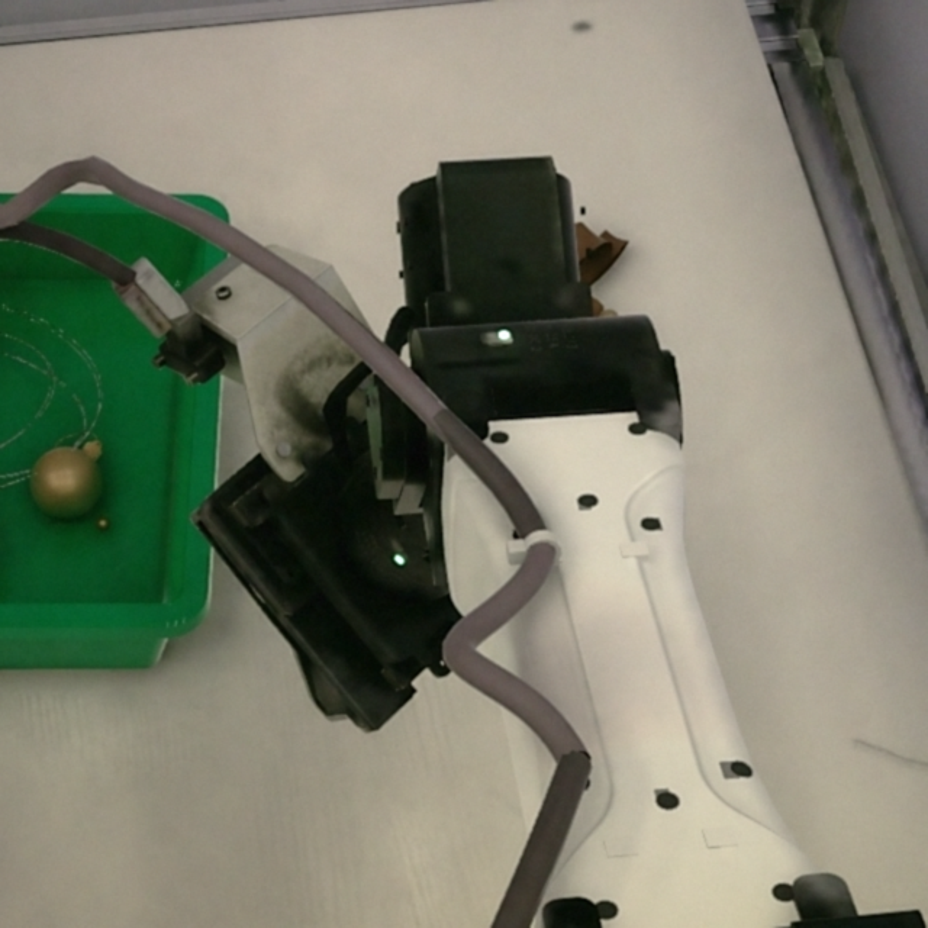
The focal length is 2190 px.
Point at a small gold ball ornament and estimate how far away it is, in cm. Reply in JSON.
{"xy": [73, 473], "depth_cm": 100.2}
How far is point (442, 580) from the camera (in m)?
0.607
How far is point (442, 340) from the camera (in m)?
0.605
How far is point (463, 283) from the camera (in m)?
0.662
